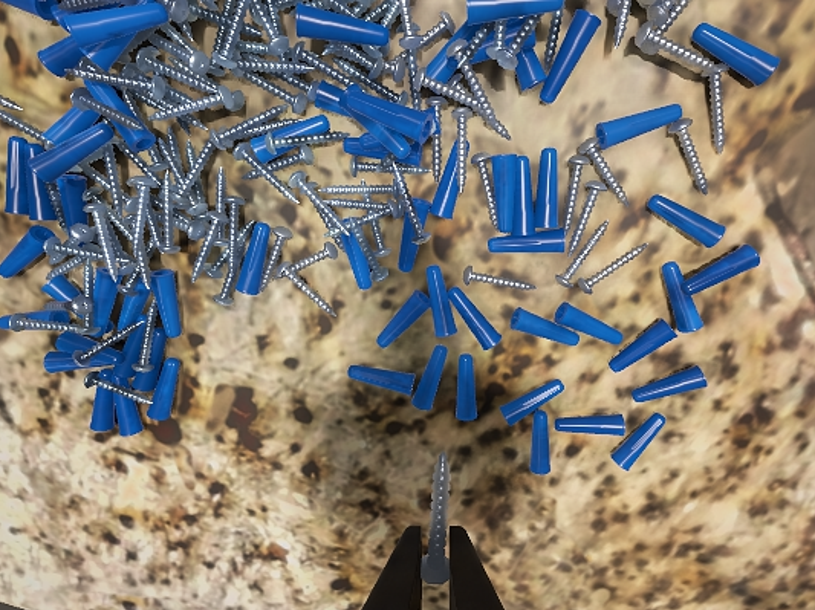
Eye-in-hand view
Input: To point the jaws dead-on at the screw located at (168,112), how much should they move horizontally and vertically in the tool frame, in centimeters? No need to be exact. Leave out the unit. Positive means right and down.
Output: (-9, -9)
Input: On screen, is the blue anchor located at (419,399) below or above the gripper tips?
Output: above
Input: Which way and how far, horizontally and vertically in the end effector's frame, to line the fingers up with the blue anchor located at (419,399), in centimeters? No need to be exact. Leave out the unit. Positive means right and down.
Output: (-1, 2)
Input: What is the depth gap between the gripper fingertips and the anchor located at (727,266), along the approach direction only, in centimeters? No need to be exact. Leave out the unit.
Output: 9
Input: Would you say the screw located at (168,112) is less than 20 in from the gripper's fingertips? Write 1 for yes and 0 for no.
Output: 1
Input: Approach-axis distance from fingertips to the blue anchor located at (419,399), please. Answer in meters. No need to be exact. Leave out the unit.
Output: 0.09
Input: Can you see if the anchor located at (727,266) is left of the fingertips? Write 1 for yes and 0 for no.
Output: 0
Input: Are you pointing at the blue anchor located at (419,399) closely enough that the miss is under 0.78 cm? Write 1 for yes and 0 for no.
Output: 0
